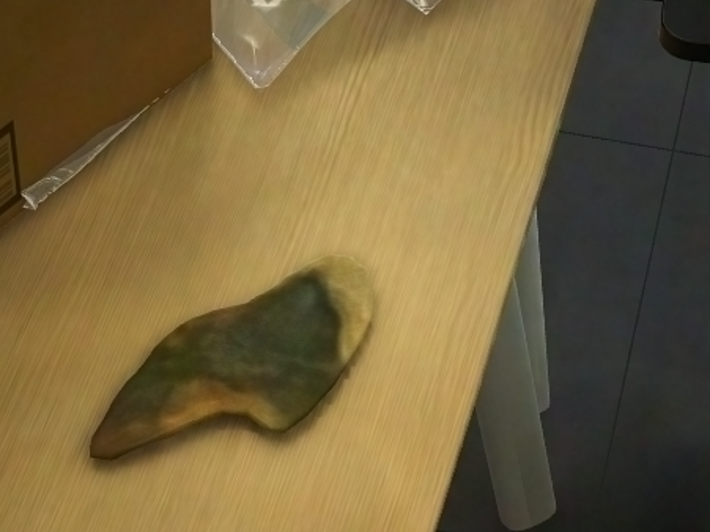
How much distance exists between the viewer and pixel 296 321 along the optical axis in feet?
6.579

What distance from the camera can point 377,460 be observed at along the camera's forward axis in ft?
6.364

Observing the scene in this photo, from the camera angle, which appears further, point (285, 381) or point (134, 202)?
point (134, 202)

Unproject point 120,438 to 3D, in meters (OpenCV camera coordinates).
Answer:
(-0.146, 0.107, 1.928)

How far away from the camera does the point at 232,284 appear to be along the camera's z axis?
2039mm

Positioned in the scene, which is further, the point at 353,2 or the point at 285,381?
the point at 353,2

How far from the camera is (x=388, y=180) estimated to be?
210.8 cm

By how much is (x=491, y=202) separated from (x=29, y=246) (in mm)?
313

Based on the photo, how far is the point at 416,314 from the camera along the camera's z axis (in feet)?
6.642

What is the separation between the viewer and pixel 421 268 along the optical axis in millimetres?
2052

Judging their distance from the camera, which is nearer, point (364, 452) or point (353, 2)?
point (364, 452)

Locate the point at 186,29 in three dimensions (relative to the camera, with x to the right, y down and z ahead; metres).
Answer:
(-0.116, -0.164, 2.136)

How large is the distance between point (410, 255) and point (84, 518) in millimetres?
304

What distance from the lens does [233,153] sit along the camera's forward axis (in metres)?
2.122

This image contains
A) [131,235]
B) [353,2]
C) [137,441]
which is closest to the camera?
[137,441]

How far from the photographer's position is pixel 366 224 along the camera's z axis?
2079 millimetres

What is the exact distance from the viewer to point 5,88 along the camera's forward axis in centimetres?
199.2

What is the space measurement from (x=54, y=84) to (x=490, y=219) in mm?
306

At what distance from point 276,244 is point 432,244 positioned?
0.104 metres

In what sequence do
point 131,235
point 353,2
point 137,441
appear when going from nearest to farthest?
point 137,441 < point 131,235 < point 353,2

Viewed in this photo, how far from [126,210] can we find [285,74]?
6.71 inches

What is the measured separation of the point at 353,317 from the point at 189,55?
25.8cm

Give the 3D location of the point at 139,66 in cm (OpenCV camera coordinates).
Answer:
(-14.7, -13.6, 211.0)
